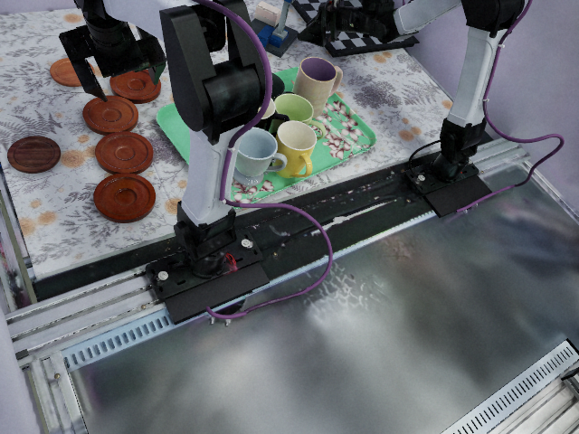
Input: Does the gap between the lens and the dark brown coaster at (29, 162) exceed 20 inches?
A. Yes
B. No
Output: A
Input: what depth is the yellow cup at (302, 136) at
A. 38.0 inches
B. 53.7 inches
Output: A
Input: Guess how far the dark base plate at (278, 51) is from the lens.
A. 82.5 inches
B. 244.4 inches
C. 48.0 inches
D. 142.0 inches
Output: C
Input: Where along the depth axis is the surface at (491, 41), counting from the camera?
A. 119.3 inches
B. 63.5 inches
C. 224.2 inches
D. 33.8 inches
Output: D
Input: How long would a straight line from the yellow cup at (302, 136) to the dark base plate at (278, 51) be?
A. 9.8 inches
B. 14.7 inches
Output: B
